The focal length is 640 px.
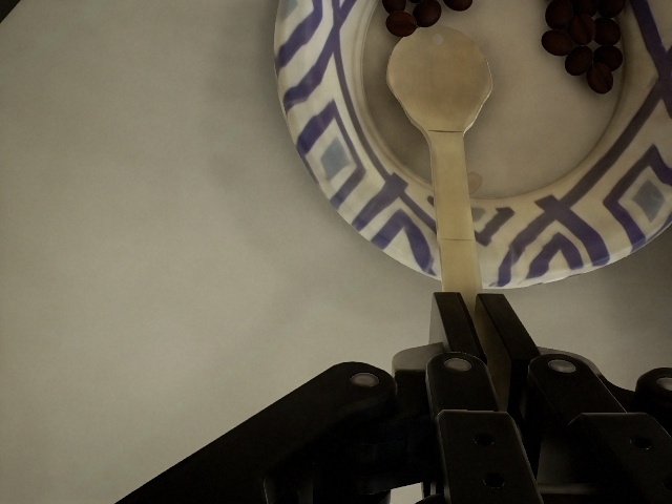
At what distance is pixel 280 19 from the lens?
0.203m

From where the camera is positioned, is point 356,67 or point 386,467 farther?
point 356,67

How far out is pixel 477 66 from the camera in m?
0.232

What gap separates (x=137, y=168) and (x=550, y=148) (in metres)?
0.155

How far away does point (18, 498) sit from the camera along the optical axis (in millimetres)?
252

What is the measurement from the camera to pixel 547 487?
95 mm

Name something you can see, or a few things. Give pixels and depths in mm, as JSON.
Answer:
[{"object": "spoon", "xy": [448, 86], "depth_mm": 233}]

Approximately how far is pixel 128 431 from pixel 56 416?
29mm

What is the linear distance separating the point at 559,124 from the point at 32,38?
19.9cm

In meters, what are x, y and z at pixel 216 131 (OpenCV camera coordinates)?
(-0.045, -0.045, 0.242)

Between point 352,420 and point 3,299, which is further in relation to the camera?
point 3,299

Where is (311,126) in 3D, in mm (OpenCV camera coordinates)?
(-8, -40, 204)

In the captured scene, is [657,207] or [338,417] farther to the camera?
[657,207]

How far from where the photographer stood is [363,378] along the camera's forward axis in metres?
0.118

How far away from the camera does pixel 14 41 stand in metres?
0.241

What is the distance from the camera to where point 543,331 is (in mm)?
246

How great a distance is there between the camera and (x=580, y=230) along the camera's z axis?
20.8 centimetres

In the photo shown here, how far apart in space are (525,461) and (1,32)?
24.2cm
